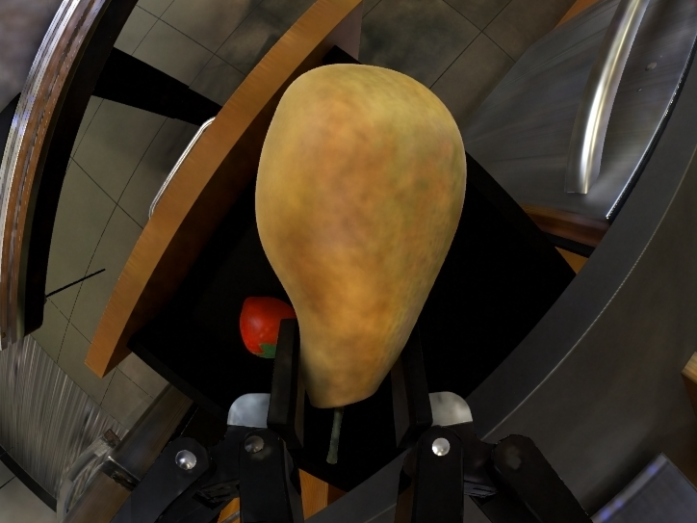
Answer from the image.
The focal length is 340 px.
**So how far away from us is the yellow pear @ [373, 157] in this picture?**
approx. 67 millimetres

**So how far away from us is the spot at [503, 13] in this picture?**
approx. 819 millimetres

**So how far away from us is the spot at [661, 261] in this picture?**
approx. 128 millimetres

